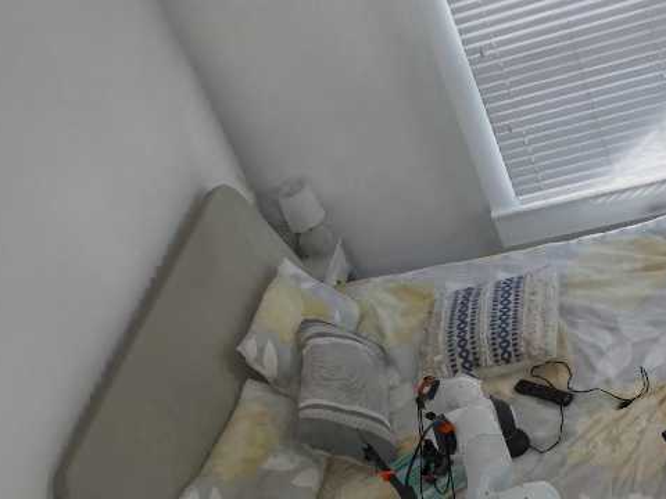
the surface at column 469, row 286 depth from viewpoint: 4.2 m
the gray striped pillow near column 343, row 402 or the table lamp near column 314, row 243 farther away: the table lamp
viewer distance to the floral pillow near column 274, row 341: 3.8 m
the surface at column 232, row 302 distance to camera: 4.0 m
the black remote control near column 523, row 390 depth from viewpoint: 3.6 m
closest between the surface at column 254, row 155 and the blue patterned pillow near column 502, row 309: the blue patterned pillow near column 502, row 309
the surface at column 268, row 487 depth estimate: 3.4 m
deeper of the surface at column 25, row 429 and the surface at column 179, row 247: the surface at column 179, row 247
